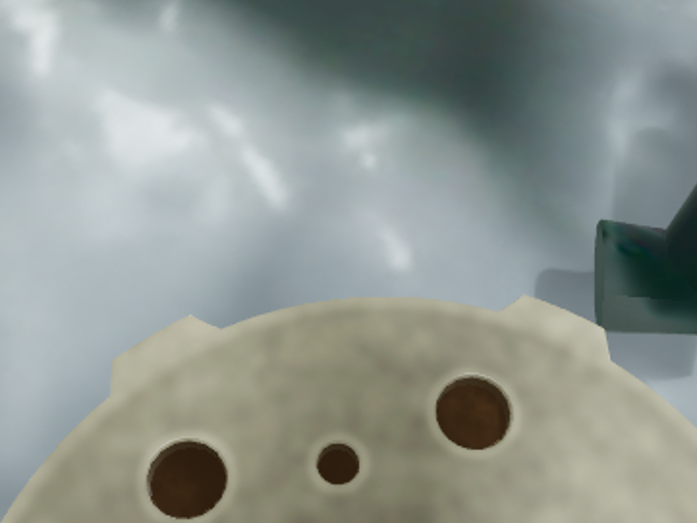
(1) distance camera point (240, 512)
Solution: 11.8 centimeters
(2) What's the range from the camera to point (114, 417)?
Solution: 12.3 centimeters
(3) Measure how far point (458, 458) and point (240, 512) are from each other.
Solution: 2.6 centimeters
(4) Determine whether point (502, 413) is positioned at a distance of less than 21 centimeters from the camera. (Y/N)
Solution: Y
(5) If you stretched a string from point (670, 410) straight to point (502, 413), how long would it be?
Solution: 2.1 centimeters
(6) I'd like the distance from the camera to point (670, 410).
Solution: 12.6 centimeters
